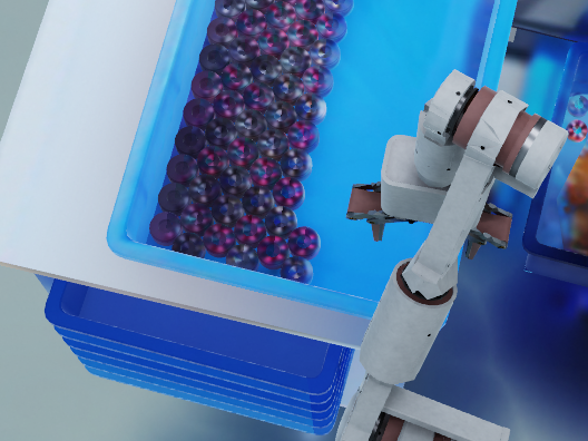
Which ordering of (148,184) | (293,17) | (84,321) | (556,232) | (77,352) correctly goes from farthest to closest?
(556,232)
(77,352)
(84,321)
(293,17)
(148,184)

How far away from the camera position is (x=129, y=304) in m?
1.776

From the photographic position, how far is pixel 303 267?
145.6 cm

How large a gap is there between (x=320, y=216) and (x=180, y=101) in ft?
0.663

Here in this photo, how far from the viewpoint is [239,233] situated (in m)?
1.471

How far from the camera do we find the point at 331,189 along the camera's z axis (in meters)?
1.501

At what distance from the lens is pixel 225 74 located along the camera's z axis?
1535 millimetres

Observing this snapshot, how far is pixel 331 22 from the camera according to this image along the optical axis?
1559 mm

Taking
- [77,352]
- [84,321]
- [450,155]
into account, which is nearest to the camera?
[450,155]

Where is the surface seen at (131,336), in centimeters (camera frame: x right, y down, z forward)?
(-19.9, 14.3, 167.9)

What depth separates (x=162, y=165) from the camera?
4.902ft

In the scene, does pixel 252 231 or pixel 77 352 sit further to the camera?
pixel 77 352

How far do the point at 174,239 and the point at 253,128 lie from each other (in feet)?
0.509

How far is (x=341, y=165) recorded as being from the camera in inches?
59.47

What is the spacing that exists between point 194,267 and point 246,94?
23.8 cm

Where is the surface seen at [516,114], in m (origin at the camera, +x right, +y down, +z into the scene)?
(0.151, -0.072, 0.921)

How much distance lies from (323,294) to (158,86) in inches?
11.39

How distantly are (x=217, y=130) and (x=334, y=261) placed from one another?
0.650ft

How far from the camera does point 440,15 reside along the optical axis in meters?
1.568

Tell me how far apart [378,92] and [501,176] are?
0.594 m

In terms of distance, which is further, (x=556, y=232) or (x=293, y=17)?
(x=556, y=232)

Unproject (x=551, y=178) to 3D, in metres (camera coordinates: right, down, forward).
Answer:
(0.424, -0.069, 2.223)

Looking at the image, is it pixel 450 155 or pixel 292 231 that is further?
pixel 292 231
